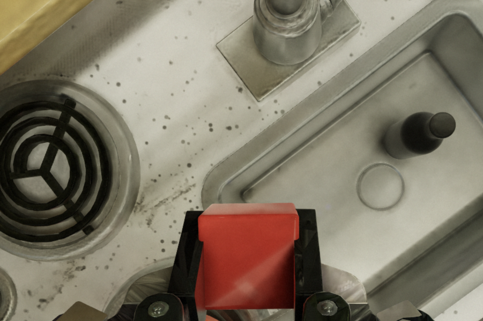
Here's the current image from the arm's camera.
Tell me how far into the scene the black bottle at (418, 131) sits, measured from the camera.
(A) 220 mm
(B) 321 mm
(B)
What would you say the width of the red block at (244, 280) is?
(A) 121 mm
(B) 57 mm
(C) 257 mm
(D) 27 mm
(D)
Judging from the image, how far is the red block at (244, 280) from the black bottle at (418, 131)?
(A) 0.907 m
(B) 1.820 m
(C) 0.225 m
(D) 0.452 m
(C)
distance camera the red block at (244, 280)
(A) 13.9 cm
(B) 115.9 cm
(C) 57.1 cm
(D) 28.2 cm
(A)
